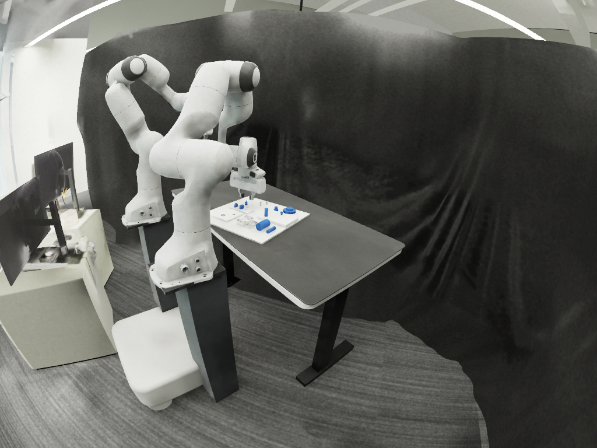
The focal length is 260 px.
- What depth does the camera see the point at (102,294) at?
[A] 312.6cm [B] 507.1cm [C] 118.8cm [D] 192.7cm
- C
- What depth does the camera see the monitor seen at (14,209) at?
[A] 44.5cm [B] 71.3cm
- B
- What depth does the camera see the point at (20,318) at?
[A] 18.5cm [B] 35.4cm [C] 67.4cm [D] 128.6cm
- C
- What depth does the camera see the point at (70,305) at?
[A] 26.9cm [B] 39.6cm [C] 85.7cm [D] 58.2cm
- C
